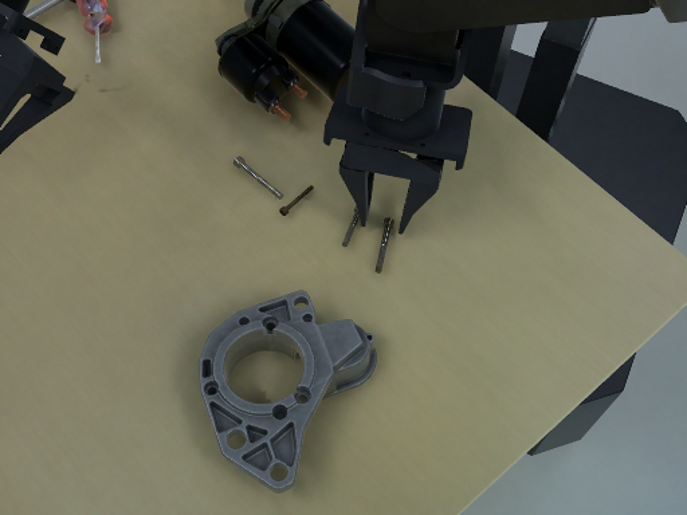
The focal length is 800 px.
When the grey metal housing at (278,432) and the silver-grey bolt at (240,164) are compared by distance to the camera, the closer is the grey metal housing.
Comparing how far point (15,52) and the small red handled screwdriver at (94,27) are from the camera, the nearer is point (15,52).
Comparing how far point (255,342) and point (593,10) are from the camera, the nearer is point (593,10).
Point (537,83) has a depth from the camera of 100.9 centimeters.
